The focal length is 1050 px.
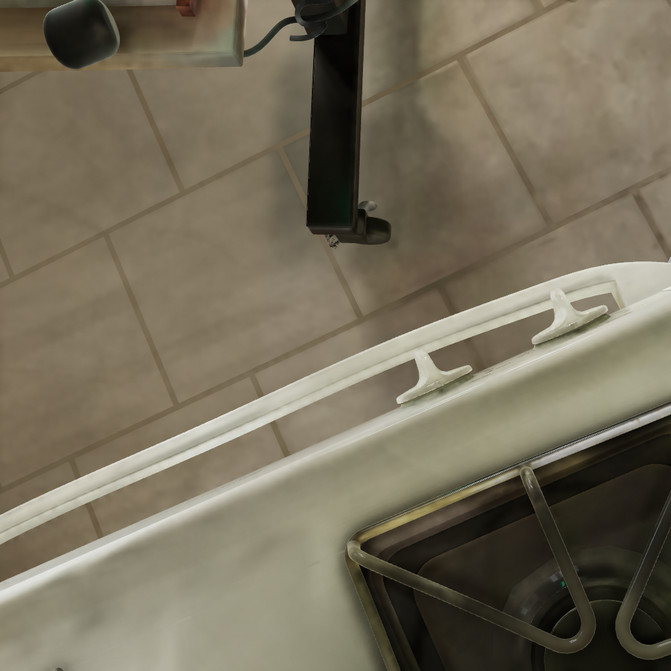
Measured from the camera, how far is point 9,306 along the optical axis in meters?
1.65

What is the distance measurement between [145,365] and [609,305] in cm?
69.1

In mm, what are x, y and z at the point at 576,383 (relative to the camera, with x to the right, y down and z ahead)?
(132, 26, 571)

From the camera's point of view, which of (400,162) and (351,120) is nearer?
(351,120)

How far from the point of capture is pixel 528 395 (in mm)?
572

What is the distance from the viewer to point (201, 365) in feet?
5.17

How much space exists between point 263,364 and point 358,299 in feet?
0.56

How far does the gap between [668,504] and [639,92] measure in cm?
113.1

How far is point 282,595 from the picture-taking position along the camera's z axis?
22.98 inches

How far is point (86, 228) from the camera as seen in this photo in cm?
165.0

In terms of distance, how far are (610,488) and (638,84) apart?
1.09 metres

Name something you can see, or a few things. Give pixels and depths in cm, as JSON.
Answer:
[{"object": "burner knob", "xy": [571, 319], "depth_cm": 62.0}, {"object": "white stove", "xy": [643, 284], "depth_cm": 69.8}, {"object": "grate", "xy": [532, 633], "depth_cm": 51.9}]

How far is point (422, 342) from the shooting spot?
72.0 cm

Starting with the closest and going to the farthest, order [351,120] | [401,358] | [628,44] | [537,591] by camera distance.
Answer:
[537,591]
[401,358]
[351,120]
[628,44]

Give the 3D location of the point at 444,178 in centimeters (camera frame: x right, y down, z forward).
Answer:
(16.2, -23.4, 155.6)

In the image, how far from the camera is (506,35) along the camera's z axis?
157.7 centimetres

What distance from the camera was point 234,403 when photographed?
1557 millimetres

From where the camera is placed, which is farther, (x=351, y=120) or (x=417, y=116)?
(x=417, y=116)
